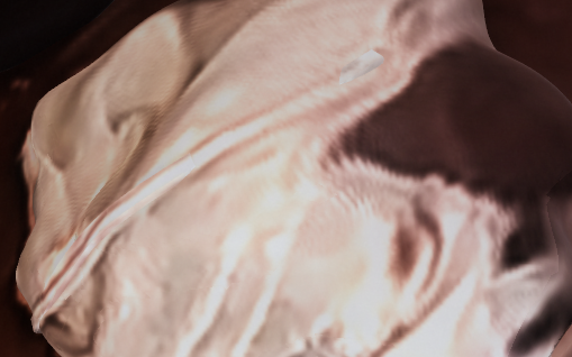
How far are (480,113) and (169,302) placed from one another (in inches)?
5.24

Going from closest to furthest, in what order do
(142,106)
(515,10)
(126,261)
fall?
(126,261)
(142,106)
(515,10)

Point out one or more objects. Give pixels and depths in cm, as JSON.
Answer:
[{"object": "white rag", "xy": [325, 92], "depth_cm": 49.6}]

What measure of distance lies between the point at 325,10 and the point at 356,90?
0.04m

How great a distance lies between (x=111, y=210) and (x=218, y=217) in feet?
0.12

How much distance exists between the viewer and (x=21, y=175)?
1.734 feet

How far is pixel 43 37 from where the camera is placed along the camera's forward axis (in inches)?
21.92

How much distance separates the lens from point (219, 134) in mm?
470

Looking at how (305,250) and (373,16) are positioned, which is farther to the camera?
(373,16)

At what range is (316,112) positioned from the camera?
48.7 centimetres

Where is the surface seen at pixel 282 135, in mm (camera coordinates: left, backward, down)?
(1, -474, -15)

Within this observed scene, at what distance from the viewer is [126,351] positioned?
458 mm

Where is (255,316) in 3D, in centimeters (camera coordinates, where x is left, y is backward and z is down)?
(1.0, -46.0, 4.6)

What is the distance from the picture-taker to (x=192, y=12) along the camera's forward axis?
1.754 feet

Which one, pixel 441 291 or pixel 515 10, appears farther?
pixel 515 10

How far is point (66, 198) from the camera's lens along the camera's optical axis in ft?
1.63

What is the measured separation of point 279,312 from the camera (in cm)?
46.0
